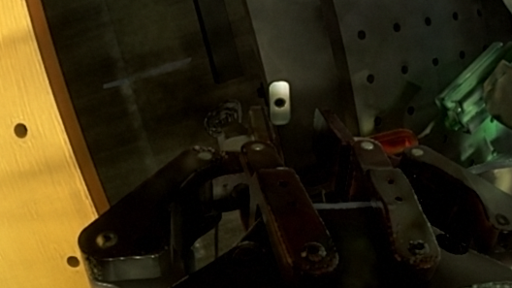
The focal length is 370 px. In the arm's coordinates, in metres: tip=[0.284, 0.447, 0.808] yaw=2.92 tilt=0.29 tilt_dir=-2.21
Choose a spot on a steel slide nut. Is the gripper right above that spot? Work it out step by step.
Steel slide nut: at (274, 90)
Going straight down, the gripper lands at: (190, 69)
Gap right in the picture ~ 0.002 m
Gap up in the picture ~ 0.013 m, after correcting for the viewing angle (in raw pixels, the point is below the landing spot)
Picture right, in the arm's axes = (cos(yaw), sin(yaw)) = (cos(2.92), sin(2.92)) = (-0.976, 0.220)
Picture up, in the arm's axes = (-sin(yaw), cos(yaw)) = (-0.220, -0.976)
Move = gap right * picture right + gap up * picture up = 0.002 * (-0.976, 0.220) + 0.013 * (-0.220, -0.976) = (-0.005, -0.012) m
Target = tip + move = (0.284, 0.447) + (-0.005, -0.012) = (0.279, 0.435) m
Distance to move = sqrt((-0.005)**2 + (-0.012)**2) = 0.013 m
Lined up (within 0.02 m)? 0.013 < 0.02, so yes
